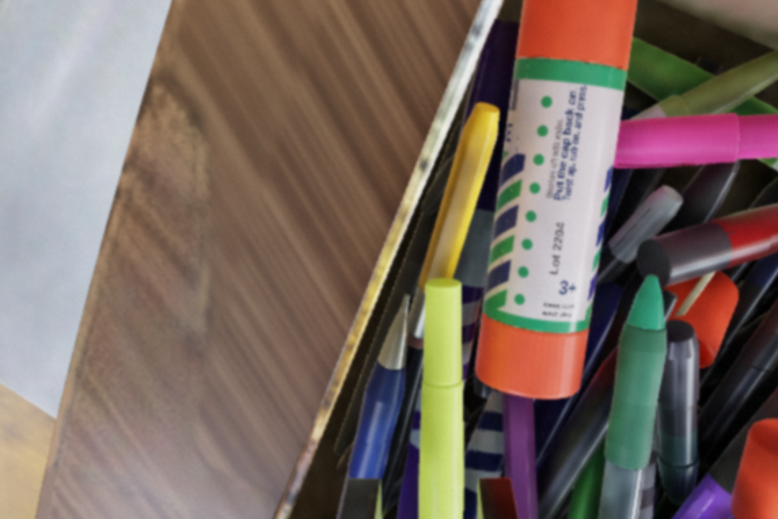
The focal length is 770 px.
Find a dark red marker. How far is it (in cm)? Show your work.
Position in the image: (729, 235)
Opposite edges: (727, 216), (742, 263)
Span in pixels = √((742 − 727)² + (263 − 216)²) = 49 px
Actual span ≈ 1.2 cm
Distance = focal length × actual span / span in pixels = 770 × 1.2 / 49 = 18.9 cm
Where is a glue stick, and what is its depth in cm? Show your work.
Position in the image: (545, 196)
Opposite edges: (501, 165), (610, 180)
Span in pixels = √((610 − 501)² + (180 − 165)²) = 110 px
Actual span ≈ 2.6 cm
Distance = focal length × actual span / span in pixels = 770 × 2.6 / 110 = 18.2 cm
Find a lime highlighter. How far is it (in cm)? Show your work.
Position in the image: (447, 389)
Opposite edges: (419, 439), (462, 439)
Span in pixels = 462 − 419 = 43 px
Actual span ≈ 1.0 cm
Distance = focal length × actual span / span in pixels = 770 × 1.0 / 43 = 17.9 cm
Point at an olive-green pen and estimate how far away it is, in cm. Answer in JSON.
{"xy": [731, 90], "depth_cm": 19.9}
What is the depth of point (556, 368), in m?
0.180
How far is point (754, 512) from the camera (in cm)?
18.3
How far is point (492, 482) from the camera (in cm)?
16.4
